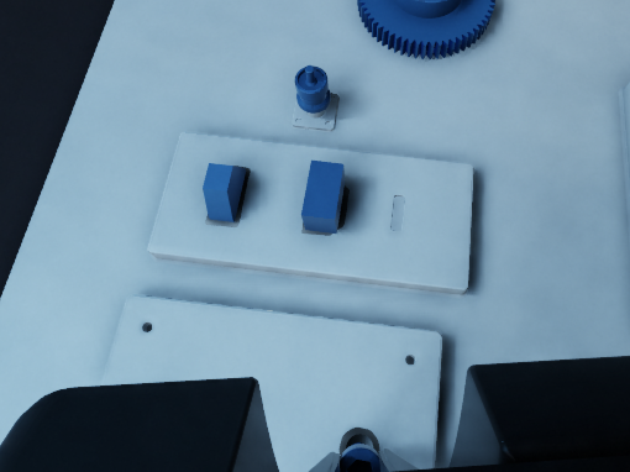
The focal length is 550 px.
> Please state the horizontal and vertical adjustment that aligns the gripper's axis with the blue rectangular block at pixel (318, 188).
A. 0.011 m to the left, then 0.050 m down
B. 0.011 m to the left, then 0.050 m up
B. 0.011 m to the left, then 0.050 m up
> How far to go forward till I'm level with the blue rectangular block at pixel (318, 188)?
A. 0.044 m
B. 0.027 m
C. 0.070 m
C. 0.070 m
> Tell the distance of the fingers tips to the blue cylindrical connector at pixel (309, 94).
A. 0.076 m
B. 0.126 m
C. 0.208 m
B. 0.126 m
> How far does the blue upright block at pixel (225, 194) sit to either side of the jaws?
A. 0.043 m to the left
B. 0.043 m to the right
A. 0.043 m to the left
